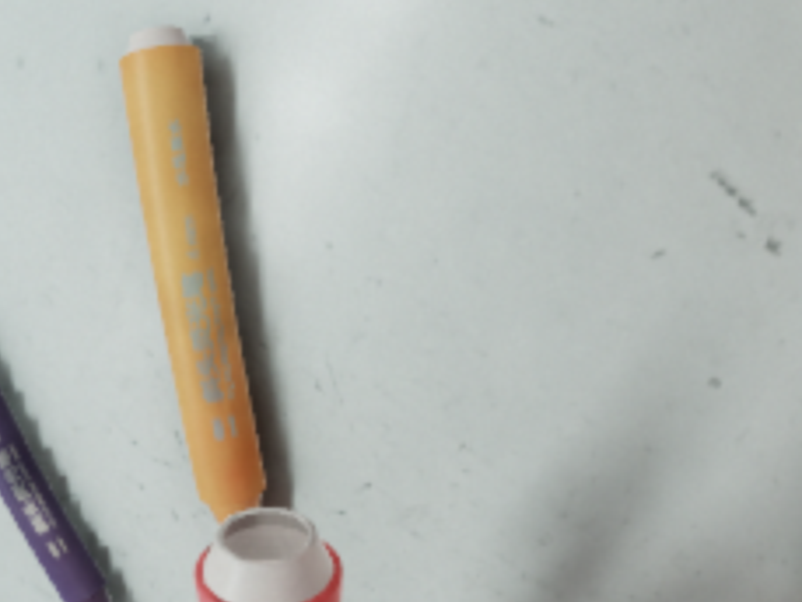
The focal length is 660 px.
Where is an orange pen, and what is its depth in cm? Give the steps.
Pixel: (169, 71)
Endpoints: (154, 280), (226, 269)
Apparent size = sqrt((226 - 154)**2 + (280 - 269)**2) = 73 px
True size ~ 1.4 cm
Distance from the camera = focal length * true size / apparent size = 660 * 1.4 / 73 = 12.7 cm
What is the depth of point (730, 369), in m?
0.099
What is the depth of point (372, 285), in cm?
12.3
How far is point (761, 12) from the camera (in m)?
0.083
